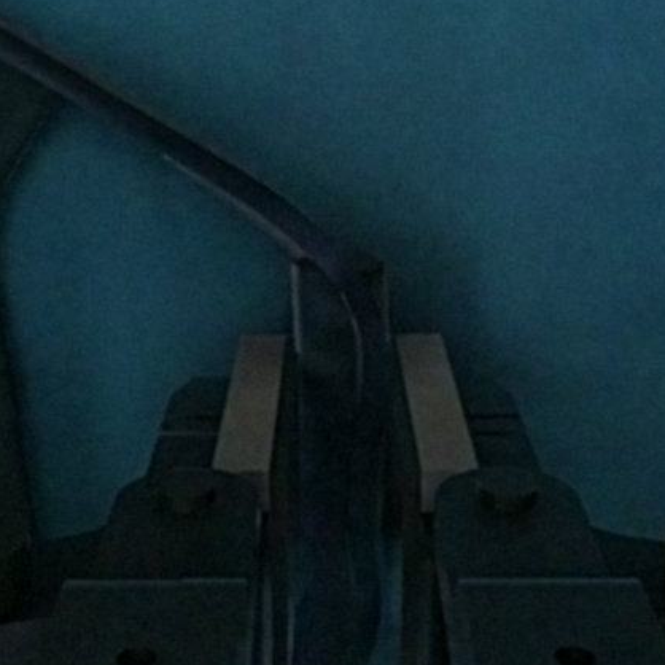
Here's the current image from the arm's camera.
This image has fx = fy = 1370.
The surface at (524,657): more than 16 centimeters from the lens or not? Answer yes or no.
no
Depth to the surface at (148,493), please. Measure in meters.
The depth is 0.115 meters.
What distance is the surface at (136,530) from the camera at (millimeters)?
109 millimeters, roughly.
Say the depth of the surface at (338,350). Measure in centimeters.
I'd say 14.3 centimeters.
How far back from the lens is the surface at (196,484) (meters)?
Roughly 0.113 meters.
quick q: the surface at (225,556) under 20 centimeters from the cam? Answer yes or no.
yes
